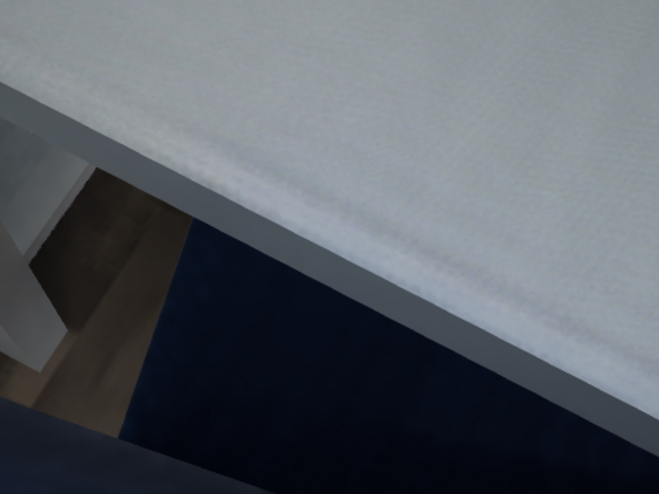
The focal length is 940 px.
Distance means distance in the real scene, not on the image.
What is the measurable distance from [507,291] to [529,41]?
84mm

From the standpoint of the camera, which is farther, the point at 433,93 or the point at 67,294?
the point at 67,294

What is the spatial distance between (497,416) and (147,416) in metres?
0.202

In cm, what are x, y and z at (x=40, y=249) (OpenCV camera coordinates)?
(-31.4, 0.2, 103.0)

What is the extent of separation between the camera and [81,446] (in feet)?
1.327

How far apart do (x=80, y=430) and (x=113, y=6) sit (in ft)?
0.696

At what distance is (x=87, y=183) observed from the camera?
1.064 metres

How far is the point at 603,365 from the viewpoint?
0.841 feet

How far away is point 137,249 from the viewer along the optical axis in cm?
104.0

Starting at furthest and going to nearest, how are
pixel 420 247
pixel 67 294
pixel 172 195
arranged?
pixel 67 294 > pixel 172 195 > pixel 420 247

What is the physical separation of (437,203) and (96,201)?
0.840 meters

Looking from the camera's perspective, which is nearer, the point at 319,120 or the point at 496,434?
the point at 319,120

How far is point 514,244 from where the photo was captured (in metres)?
0.267

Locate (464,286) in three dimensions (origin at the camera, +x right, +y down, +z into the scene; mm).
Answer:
(38, 11, 261)

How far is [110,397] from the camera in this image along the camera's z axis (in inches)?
38.51

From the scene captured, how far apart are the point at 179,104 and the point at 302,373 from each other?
0.982 ft

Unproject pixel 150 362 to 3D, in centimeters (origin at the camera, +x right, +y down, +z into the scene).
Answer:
(-10.4, 6.8, 55.0)

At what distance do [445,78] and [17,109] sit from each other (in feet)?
0.425

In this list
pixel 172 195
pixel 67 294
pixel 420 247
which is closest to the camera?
pixel 420 247

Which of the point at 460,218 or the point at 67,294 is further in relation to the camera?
the point at 67,294

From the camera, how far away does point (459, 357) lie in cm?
56.1

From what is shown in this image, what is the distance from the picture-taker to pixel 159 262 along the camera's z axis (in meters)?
1.037

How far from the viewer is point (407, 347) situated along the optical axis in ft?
1.838
